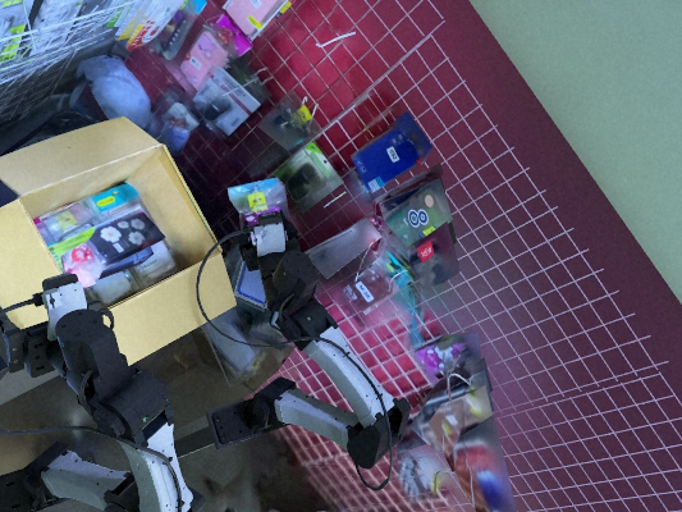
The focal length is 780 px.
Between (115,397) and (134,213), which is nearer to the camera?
(115,397)

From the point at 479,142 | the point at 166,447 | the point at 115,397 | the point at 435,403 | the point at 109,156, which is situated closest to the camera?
the point at 115,397

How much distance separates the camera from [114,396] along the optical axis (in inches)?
37.47

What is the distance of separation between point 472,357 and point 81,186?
3.083 ft

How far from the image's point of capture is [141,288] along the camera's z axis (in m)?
1.562

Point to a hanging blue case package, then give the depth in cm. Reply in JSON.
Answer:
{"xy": [399, 138], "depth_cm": 153.0}

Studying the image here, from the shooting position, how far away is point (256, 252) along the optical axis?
146.1cm

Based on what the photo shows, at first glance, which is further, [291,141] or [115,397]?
[291,141]

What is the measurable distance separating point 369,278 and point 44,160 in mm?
752

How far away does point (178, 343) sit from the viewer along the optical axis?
1.859 m

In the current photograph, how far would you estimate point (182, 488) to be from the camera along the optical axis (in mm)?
1073

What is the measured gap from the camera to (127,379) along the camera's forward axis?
0.994m

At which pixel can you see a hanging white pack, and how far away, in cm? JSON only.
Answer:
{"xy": [220, 110], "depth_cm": 177.9}

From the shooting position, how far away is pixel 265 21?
5.149ft

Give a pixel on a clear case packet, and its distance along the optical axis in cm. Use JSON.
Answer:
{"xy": [378, 292], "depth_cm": 178.8}

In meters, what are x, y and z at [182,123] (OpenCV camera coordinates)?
(-0.388, -0.324, 1.902)

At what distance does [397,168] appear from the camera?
61.67 inches

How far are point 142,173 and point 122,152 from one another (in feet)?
0.458

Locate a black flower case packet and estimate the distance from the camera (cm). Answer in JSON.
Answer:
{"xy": [123, 231], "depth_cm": 151.8}

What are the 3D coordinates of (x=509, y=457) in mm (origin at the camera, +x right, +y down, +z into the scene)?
(408, 488, 1907)

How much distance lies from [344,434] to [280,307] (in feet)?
0.880
